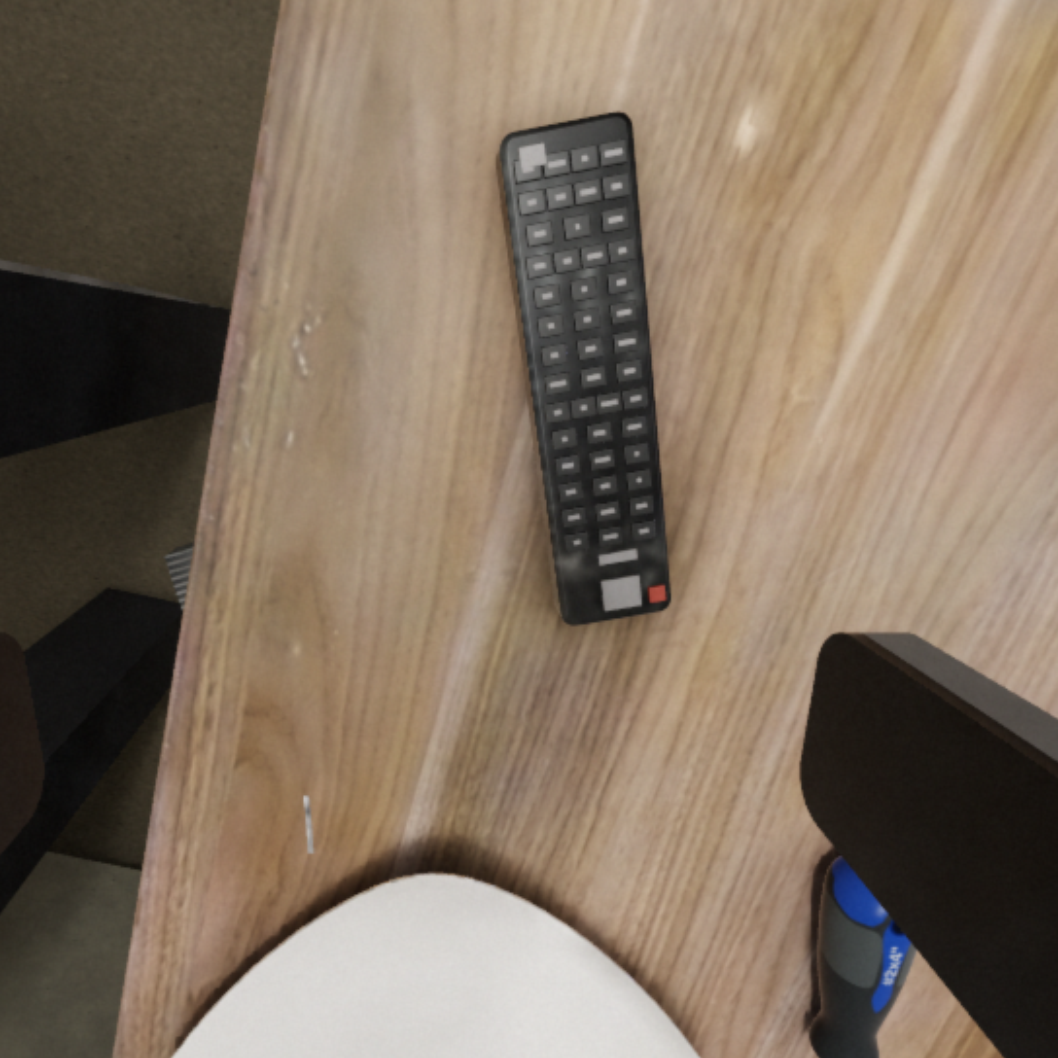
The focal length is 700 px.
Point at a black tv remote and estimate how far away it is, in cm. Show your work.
Location: (564, 286)
Edge pixels: (562, 122), (603, 620)
Size in pixels = sqrt((603 - 562)**2 + (620 - 122)**2) = 500 px
Actual size ~ 16.3 cm
Depth = focal length * actual size / size in pixels = 700 * 16.3 / 500 = 22.8 cm
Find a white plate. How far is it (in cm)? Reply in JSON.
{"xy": [424, 1010], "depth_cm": 32.9}
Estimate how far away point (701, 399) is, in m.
0.253
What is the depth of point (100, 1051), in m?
1.029
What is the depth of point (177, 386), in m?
0.915
